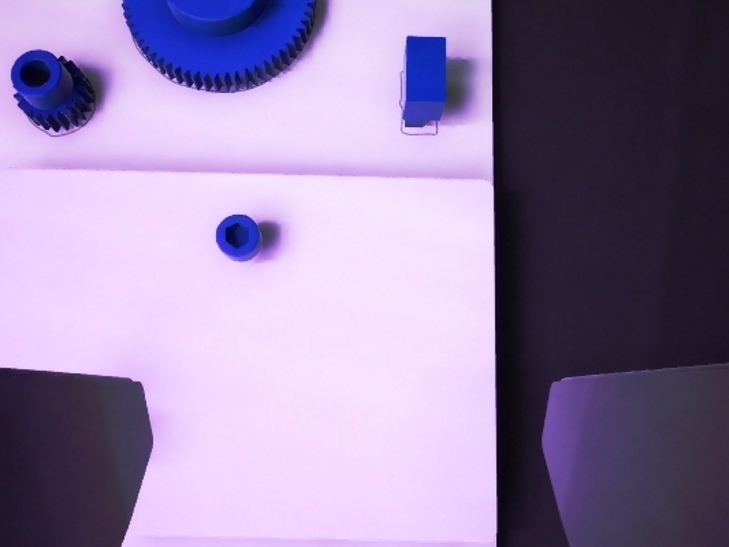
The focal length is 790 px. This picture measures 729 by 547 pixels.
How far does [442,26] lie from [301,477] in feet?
0.501

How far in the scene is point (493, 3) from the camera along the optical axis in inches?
10.78

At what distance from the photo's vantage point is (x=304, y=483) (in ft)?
0.733

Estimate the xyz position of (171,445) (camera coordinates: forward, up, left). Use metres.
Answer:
(0.225, -0.049, 0.055)

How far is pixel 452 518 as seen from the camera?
0.222 meters

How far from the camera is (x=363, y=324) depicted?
23.2cm

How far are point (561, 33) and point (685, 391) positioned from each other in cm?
23.1

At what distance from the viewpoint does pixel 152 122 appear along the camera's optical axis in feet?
0.843

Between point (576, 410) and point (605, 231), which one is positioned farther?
point (605, 231)

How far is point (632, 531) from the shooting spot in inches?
3.03

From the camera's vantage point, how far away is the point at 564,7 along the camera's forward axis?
0.274 metres

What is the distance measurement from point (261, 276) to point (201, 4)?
8.6 centimetres

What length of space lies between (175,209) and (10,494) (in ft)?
0.575

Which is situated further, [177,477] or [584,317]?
[584,317]

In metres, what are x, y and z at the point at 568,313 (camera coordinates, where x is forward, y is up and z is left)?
(0.254, -0.013, -0.065)

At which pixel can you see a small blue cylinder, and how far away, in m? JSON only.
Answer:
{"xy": [237, 239], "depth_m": 0.226}

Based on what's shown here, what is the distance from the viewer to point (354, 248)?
236 millimetres

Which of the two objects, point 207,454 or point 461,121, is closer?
point 207,454
